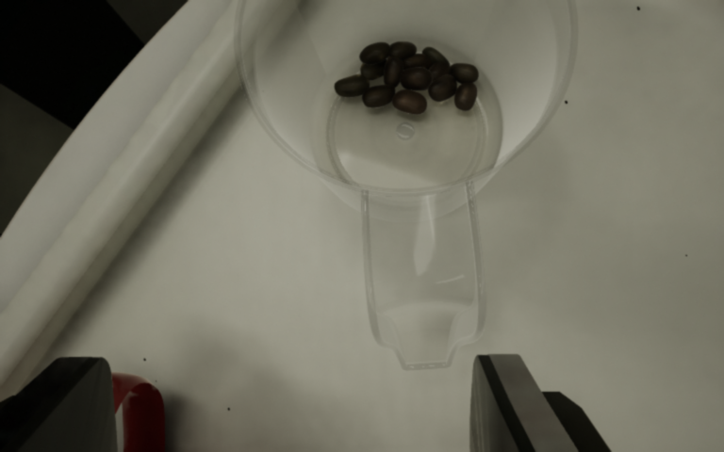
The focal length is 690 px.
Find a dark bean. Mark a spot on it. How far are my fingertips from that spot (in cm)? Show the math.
Where the fingertips would meet: pixel (294, 389), depth ≈ 11.5 cm
Dark bean: pixel (417, 78), depth ≈ 24.1 cm
Ahead = object depth - fingertip depth = 24.1 - 11.5 = 12.6 cm
Right of the fingertips ≈ 3.0 cm
Down from the fingertips ≈ -7.8 cm
Distance = √(ahead² + right² + down²) = √(12.6² + 3.0² + (-7.8)²) = 15.1 cm
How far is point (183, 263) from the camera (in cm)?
24.5
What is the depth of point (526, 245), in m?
0.238
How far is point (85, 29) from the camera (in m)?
0.433
